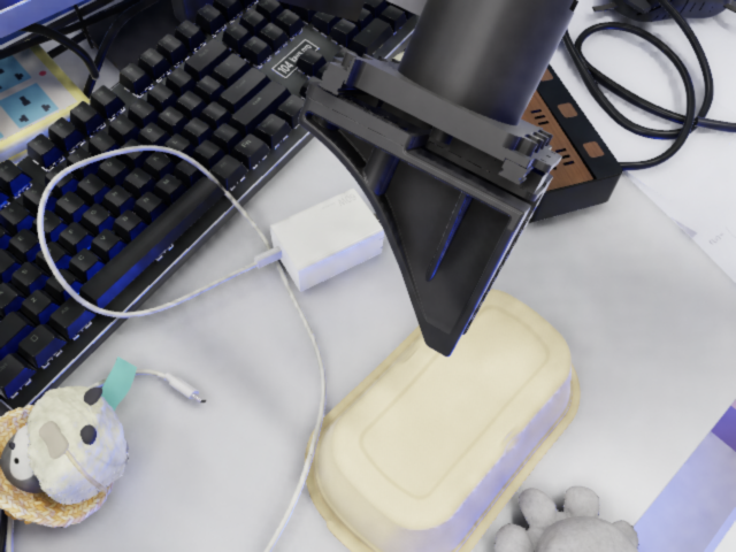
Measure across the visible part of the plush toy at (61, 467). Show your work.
True size ≈ 7.3 cm
Edges: (56, 526), (69, 386)
Size in pixels = sqrt((69 - 56)^2 + (526 - 386)^2) = 141 px
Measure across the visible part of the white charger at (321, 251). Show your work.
True size ≈ 4.9 cm
Edges: (302, 211), (333, 275)
Size in pixels = sqrt((333 - 302)^2 + (275 - 211)^2) = 71 px
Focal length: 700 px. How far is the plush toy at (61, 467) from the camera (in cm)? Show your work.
Depth = focal length * true size / size in pixels = 700 * 7.3 / 141 = 36.2 cm
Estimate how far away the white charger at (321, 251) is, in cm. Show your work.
Depth = focal length * true size / size in pixels = 700 * 4.9 / 71 = 48.3 cm
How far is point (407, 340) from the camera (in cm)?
46.6
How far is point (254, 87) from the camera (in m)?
0.521
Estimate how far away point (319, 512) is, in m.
0.408
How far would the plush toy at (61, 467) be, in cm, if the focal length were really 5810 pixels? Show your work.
Depth = focal length * true size / size in pixels = 5810 * 7.3 / 141 = 300.8 cm
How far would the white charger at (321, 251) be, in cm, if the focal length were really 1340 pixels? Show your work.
Depth = focal length * true size / size in pixels = 1340 * 4.9 / 71 = 92.5 cm
